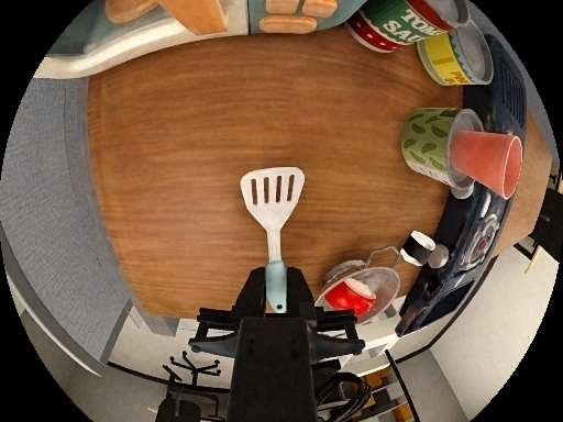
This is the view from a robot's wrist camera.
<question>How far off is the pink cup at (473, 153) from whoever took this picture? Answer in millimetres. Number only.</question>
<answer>79</answer>
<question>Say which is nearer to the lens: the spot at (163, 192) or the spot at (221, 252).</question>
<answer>spot at (163, 192)</answer>
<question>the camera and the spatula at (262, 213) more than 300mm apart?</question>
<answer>no</answer>
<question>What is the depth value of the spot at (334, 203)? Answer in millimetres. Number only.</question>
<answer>161</answer>
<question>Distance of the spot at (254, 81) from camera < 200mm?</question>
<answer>yes</answer>
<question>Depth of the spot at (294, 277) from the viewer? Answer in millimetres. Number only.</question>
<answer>128</answer>
